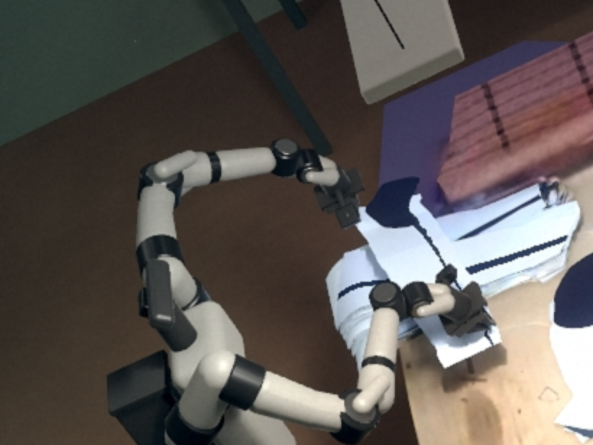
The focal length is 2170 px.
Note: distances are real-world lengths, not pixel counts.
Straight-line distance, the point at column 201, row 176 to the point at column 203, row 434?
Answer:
~63 cm
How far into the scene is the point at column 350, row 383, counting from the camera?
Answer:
~574 cm
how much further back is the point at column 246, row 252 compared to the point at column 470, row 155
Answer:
~168 cm
